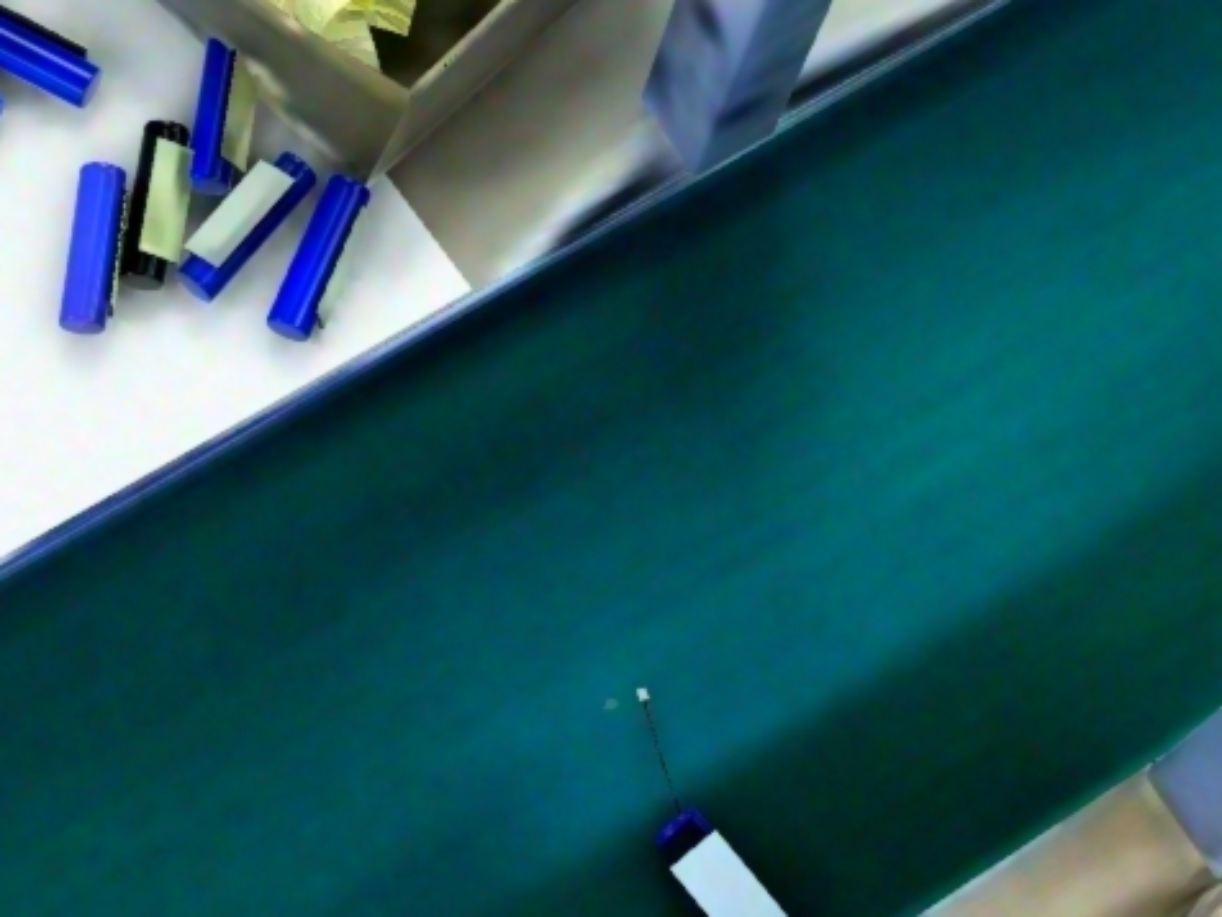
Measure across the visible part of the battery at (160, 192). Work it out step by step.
Real size ≈ 7.0 cm
Edge pixels: (144, 290), (173, 120)
Apparent size = √((173 − 144)² + (290 − 120)²) = 172 px
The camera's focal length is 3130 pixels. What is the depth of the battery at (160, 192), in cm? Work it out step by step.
Depth = focal length × real size / apparent size = 3130 × 7.0 / 172 = 127.4 cm
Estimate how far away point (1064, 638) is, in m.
1.225
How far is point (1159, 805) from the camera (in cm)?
119.4
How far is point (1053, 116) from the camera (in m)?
1.303
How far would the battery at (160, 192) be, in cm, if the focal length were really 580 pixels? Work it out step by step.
Depth = focal length × real size / apparent size = 580 × 7.0 / 172 = 23.6 cm
